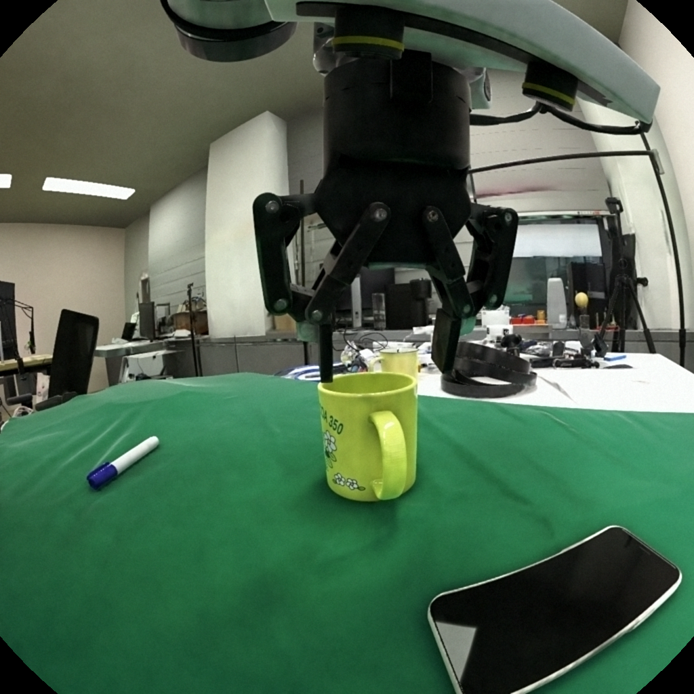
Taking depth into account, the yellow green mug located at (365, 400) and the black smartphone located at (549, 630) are 191 mm apart.
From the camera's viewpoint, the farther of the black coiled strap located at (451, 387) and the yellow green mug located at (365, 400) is the black coiled strap.
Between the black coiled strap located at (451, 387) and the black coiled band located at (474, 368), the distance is 67 mm.
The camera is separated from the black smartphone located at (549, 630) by 78 mm.
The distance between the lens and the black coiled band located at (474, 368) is 585 mm.
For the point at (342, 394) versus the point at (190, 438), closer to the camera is the point at (342, 394).
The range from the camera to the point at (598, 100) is 65 mm.
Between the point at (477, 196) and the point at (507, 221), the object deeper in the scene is the point at (477, 196).
